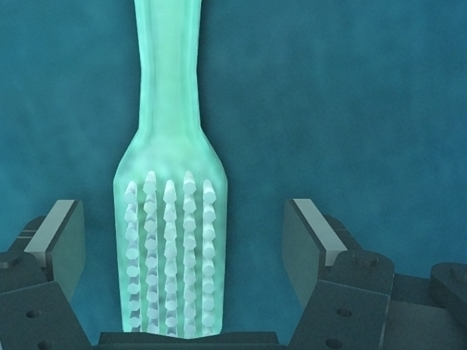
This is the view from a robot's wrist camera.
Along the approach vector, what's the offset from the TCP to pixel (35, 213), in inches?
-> 0.7 in
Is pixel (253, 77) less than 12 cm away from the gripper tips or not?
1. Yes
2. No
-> 1
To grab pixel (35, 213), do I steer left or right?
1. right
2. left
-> 2
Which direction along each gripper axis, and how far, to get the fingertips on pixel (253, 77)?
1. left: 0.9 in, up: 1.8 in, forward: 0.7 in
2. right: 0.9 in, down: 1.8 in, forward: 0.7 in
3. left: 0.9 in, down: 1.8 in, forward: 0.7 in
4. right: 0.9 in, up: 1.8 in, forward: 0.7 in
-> 4
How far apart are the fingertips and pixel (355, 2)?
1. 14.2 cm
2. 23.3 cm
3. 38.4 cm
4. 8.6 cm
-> 4
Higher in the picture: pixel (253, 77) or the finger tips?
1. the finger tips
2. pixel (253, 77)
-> 2
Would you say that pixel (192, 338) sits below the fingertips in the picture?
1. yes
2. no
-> 1
